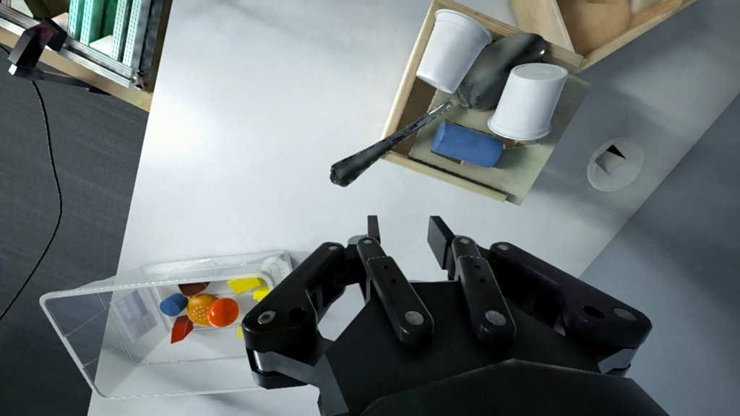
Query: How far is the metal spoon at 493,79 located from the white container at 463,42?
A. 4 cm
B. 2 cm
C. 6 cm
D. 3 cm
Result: C. 6 cm
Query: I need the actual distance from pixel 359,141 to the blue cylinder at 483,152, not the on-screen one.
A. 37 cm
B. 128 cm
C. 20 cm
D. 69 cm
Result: C. 20 cm
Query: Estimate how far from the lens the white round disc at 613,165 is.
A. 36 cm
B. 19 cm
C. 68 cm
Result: A. 36 cm
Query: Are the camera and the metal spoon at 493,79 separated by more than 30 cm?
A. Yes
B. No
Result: B. No
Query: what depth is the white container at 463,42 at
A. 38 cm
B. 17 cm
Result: B. 17 cm
